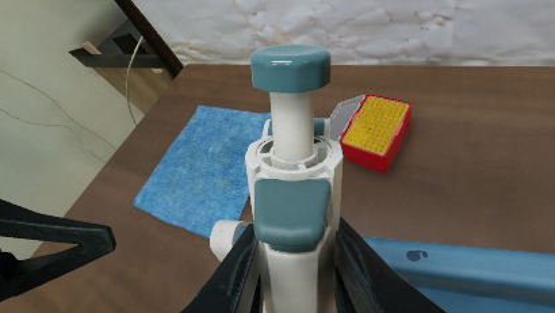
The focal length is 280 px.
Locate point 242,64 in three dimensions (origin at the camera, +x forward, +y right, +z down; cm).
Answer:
(86.4, -10.4, -29.6)

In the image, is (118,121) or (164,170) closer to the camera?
(164,170)

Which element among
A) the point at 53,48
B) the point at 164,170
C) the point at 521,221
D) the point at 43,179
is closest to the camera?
the point at 521,221

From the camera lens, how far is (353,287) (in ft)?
0.22

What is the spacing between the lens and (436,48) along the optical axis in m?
0.55

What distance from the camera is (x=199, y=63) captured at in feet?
3.14

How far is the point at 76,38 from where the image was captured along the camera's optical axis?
55.53 inches

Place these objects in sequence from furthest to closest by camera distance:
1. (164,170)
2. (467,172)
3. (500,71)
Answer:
(164,170), (500,71), (467,172)

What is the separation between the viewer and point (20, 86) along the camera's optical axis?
4.228ft

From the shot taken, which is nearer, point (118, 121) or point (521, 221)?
point (521, 221)

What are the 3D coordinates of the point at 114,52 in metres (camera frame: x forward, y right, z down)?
(1.353, -0.781, -0.516)

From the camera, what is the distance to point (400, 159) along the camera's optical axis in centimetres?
49.9

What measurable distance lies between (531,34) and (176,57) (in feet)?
3.22

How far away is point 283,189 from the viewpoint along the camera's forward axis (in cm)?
6.7

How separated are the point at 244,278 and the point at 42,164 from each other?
176.5 centimetres

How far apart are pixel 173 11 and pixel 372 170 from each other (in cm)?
70.0

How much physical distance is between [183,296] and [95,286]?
21.7cm

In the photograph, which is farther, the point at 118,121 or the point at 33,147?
the point at 118,121

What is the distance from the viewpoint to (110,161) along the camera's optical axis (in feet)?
2.72

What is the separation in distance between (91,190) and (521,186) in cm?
93.4

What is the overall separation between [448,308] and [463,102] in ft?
1.44

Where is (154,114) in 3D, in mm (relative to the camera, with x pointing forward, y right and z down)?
(878, -372, -138)

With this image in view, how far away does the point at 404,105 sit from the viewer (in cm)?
48.1
